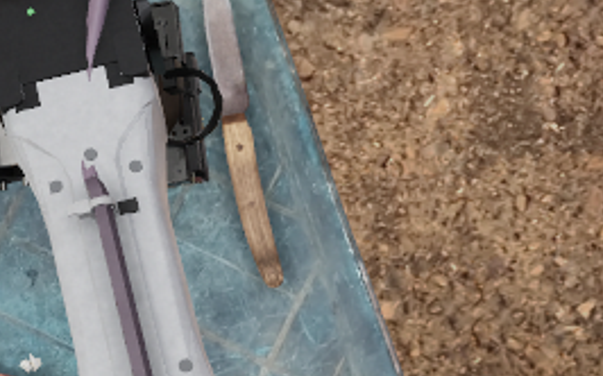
> Distance of the knife at (x=236, y=143) from the lens?
0.946 metres
> Estimate the extra distance from the camera to the surface at (x=456, y=114) compared with the surface at (x=3, y=361).
0.796 metres
> I need to know which is nearer the camera, the surface at (x=347, y=91) or the surface at (x=148, y=359).
The surface at (x=148, y=359)
> Quick one: depth of the surface at (x=218, y=238)?
0.950 metres
> Tell me the distance between the camera and the surface at (x=46, y=277).
0.943 metres
> Along the viewing direction, how far away is the surface at (x=279, y=127)?
0.960 metres
> I'd like to know the distance between the surface at (x=3, y=361) and the knife at (x=236, y=143).
0.196 metres
